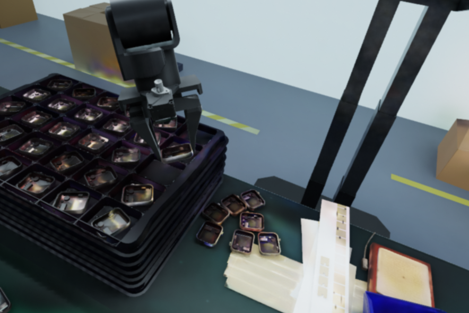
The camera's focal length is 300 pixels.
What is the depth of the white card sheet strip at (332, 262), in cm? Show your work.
Real size ~ 5.9 cm
Opposite edges: (315, 262), (348, 263)
Size in pixels = sqrt((348 - 315)**2 + (263 - 262)**2) = 33 px
Depth = focal length * real size / size in pixels = 300 * 5.9 / 33 = 53.6 cm
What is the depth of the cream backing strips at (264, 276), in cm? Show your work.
Real size ~ 11.4 cm
Opposite edges: (227, 261), (294, 288)
Size in pixels = sqrt((294 - 227)**2 + (288 - 261)**2) = 72 px
Depth = focal length * real size / size in pixels = 300 * 11.4 / 72 = 47.5 cm
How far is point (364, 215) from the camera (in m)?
1.341
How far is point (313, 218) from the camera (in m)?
0.601
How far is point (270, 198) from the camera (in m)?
0.631
